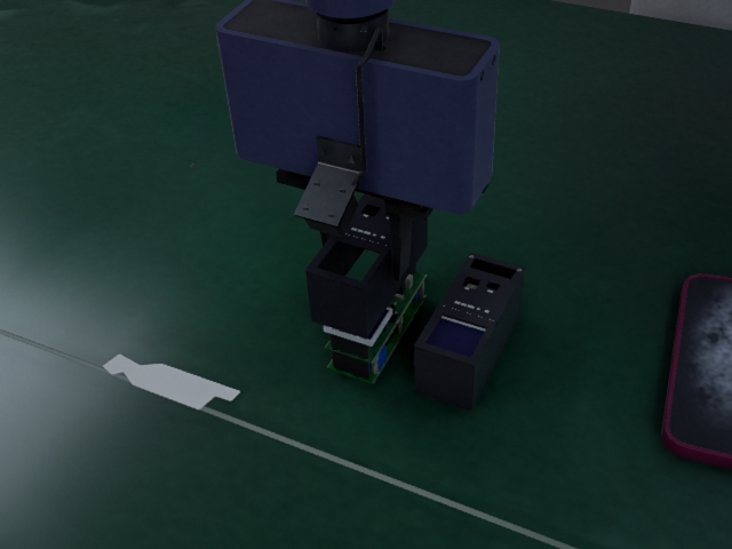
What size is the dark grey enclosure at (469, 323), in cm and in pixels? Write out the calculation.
Actual span ≈ 10.5 cm
Edge pixels: (432, 397), (502, 260)
Span in the image = √((502 - 432)² + (397 - 260)²) = 154 px
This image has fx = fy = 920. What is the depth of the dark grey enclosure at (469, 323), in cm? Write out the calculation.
Distance from the camera = focal length · actual span / span in the image = 920 · 10.5 / 154 = 62.7 cm
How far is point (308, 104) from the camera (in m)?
0.497
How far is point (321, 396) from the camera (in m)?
0.597
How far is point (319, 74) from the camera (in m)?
0.481
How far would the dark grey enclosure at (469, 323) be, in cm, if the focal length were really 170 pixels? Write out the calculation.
Distance from the camera = focal length · actual span / span in the image = 170 · 10.5 / 154 = 11.6 cm
